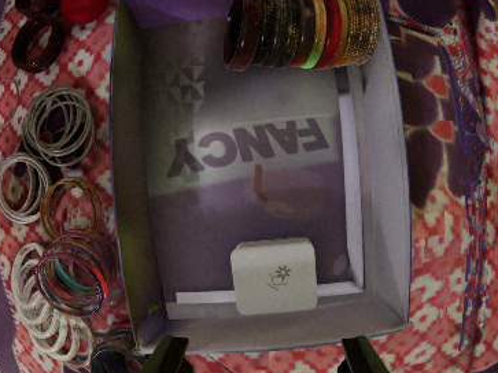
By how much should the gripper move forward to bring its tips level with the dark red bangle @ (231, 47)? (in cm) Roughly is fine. Estimated 13 centimetres.
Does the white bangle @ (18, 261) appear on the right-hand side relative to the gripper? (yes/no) No.
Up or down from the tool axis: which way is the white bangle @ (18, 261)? To aim directly at the white bangle @ (18, 261), the end effector must shift, in its own frame, down.
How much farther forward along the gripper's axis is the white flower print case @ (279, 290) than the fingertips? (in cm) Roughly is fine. 9 centimetres forward.
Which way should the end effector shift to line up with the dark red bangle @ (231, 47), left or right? Hmm, left.
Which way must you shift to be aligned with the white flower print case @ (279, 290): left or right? Right, I think.
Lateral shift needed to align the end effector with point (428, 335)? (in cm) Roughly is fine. About 17 centimetres right.
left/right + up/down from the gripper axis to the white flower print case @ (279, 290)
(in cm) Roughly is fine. The gripper should go 1 centimetre right and 1 centimetre down.
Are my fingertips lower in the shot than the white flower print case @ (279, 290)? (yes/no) Yes.
